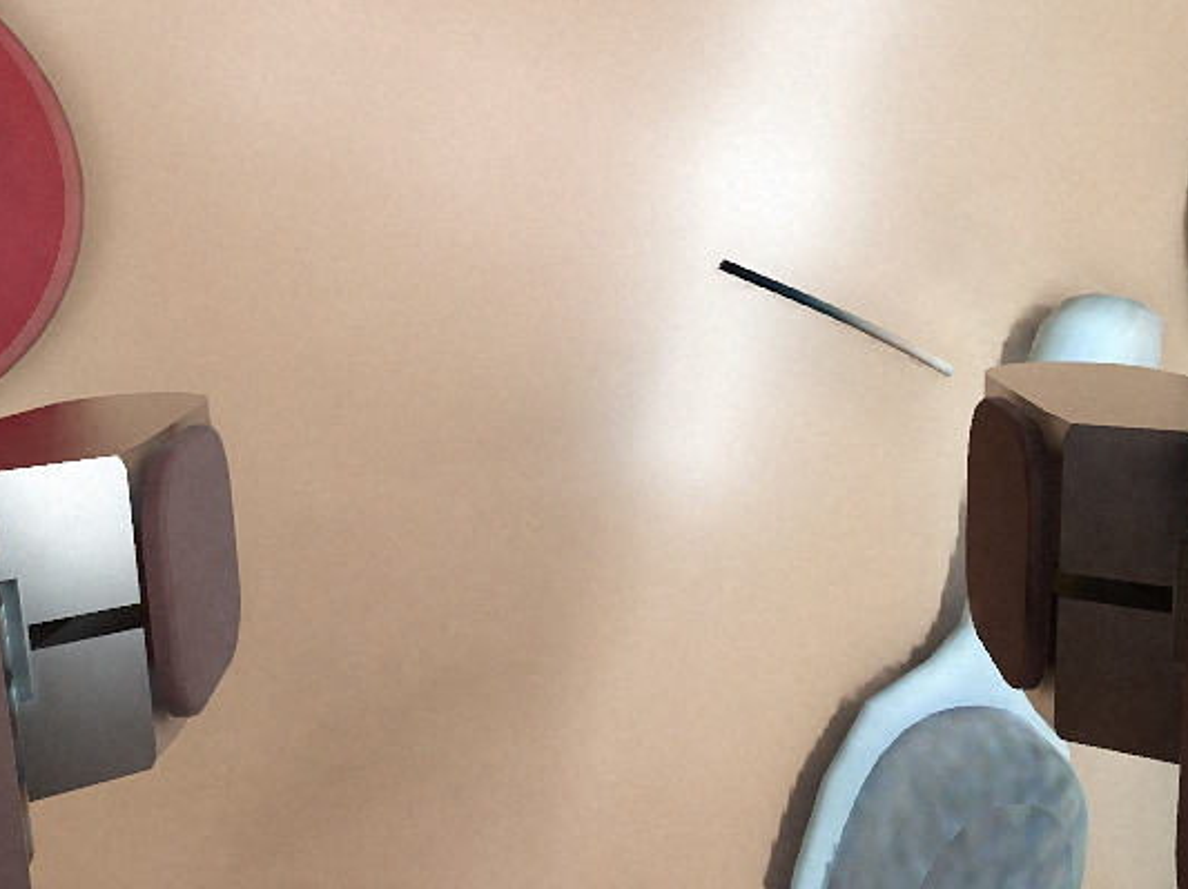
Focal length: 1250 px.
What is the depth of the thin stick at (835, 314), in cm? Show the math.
Physical span ≈ 5.8 cm
Edges: (722, 261), (953, 370)
Apparent span = √((953 - 722)² + (370 - 261)²) = 255 px
Depth = focal length × physical span / apparent span = 1250 × 5.8 / 255 = 28.4 cm
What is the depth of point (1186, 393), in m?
0.136
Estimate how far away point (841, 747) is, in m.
0.273
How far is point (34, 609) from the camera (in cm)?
11.9
